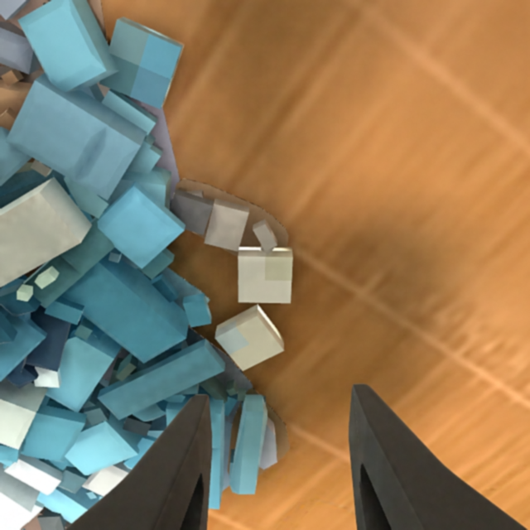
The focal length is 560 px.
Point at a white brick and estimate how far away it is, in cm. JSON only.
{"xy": [53, 233], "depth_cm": 12.9}
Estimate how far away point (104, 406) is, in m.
0.177
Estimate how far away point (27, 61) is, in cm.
12.7
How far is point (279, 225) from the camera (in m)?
0.154
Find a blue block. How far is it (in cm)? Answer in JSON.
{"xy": [145, 57], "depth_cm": 12.7}
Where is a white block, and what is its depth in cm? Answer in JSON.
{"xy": [255, 286], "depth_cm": 15.8}
